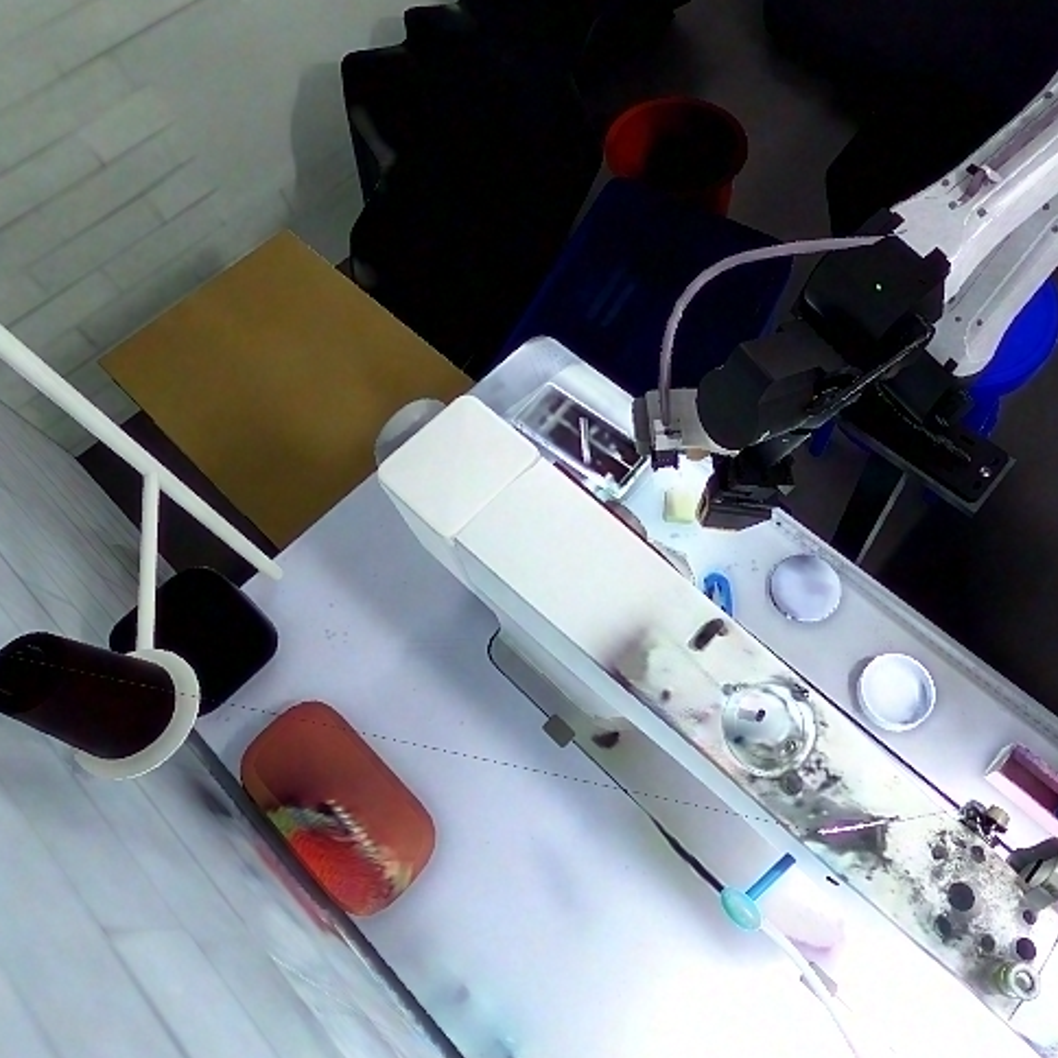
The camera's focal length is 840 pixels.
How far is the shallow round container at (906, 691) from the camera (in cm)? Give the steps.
True span ≈ 7.0 cm
Edge pixels: (869, 719), (922, 665)
Span in pixels = √((922 − 869)² + (719 − 665)²) = 76 px
Distance = focal length × true span / span in pixels = 840 × 7.0 / 76 = 77.4 cm
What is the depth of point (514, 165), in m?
1.381
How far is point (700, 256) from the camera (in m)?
1.507
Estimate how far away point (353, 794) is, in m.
0.694
